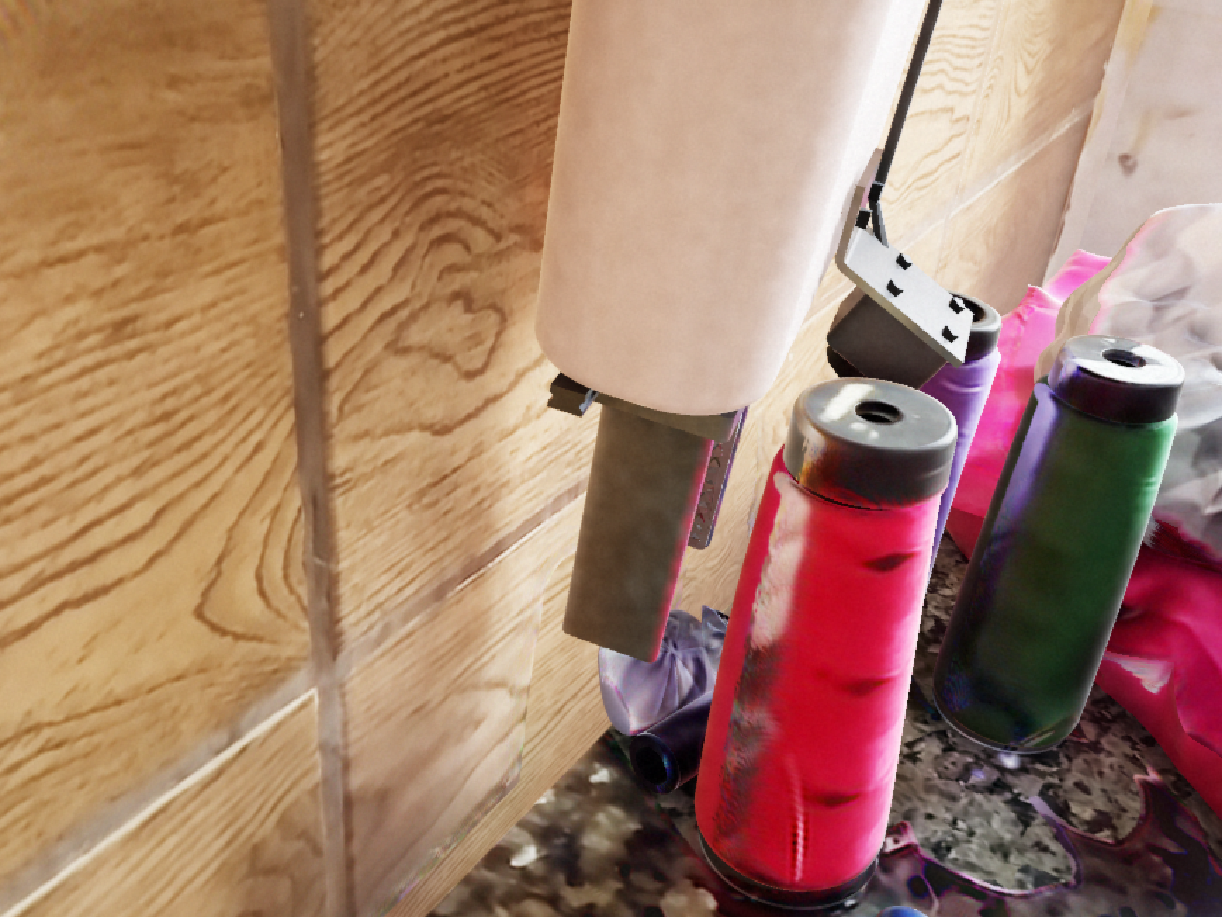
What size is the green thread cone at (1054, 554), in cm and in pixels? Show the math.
True span ≈ 12.1 cm
Endpoints: (990, 748), (1126, 339)
Span in the image = √((1126 − 990)² + (748 − 339)²) = 431 px
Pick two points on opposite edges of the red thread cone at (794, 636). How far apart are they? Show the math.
True span ≈ 4.3 cm
Endpoints: (727, 624), (913, 658)
Span in the image = √((913 − 727)² + (658 − 624)²) = 189 px
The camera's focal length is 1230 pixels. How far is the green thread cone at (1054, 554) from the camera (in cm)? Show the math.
Depth = focal length × true span ÷ span in the image = 1230 × 12.1 ÷ 431 = 34.5 cm
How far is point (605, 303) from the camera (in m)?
0.22
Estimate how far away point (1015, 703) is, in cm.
34.8
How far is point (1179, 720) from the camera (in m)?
0.35
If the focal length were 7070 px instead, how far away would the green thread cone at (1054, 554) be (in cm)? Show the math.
Depth = focal length × true span ÷ span in the image = 7070 × 12.1 ÷ 431 = 198.5 cm
